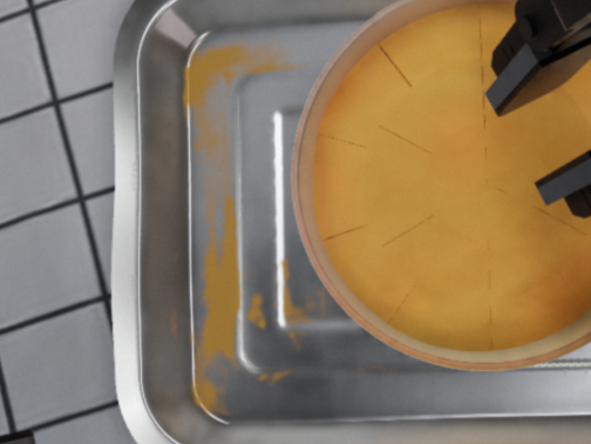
Tell which is farther away: the spot at [277, 15] or the spot at [555, 129]. Tell me briefly.
the spot at [277, 15]

Looking from the camera, how much further away is the spot at [87, 175] than the spot at [530, 324]? Answer in a sentence.
That's about 90 mm.

Give me the direct distance from the spot at [294, 356] to the spot at [87, 175]. Tell me briefly.
Close to 106 mm.

depth of the spot at [294, 356]
Answer in a sentence.
That's 343 mm.

If I'm looking through this camera, how far away is the spot at [127, 142]? Tell me briefly.
354 mm, roughly.

How far does the spot at [219, 390] lie from the point of view of this shot? Answer in a sentence.
It's 350 mm away.

Between the spot at [530, 324] and the spot at [277, 15], what's the distance? Tell me briefly.
About 149 mm apart.

So how far is the spot at [127, 142] from the spot at [219, 390]? Answer in a sentence.
I'd say 94 mm.

